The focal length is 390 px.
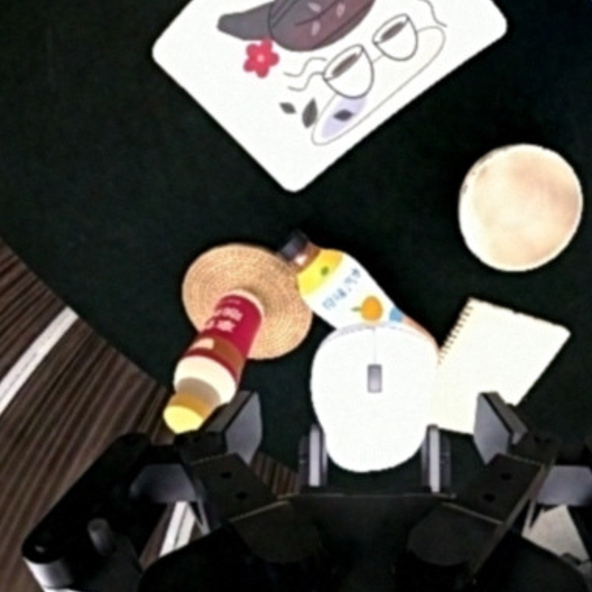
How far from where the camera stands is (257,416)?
5.76 inches

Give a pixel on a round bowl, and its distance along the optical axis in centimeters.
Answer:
[507,195], 32.3 centimeters

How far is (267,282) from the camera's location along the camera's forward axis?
0.418 metres

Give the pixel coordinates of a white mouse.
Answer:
(391, 419)

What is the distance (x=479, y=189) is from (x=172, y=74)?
31.5cm

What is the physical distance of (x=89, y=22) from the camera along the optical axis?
0.293 meters

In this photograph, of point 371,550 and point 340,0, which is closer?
point 371,550

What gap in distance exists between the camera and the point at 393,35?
269 mm

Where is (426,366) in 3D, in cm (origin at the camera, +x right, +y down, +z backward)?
(5.8, 3.2, -16.4)

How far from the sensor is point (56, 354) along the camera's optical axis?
94.5cm

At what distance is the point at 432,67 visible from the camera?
27.8 centimetres

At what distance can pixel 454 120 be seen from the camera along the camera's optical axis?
0.993 ft

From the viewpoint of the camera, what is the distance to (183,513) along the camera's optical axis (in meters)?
0.872

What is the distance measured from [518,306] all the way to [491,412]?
1.115ft

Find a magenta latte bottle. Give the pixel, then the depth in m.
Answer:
(218, 379), 0.318 m

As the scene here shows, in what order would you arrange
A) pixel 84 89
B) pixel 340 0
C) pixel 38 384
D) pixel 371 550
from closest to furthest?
1. pixel 371 550
2. pixel 340 0
3. pixel 84 89
4. pixel 38 384

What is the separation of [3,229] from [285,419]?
1.685 ft

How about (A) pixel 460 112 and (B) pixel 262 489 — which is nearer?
(B) pixel 262 489

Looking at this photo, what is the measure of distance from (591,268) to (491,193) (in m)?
0.167

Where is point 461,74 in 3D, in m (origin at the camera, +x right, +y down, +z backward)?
(0.140, -0.198, -0.278)
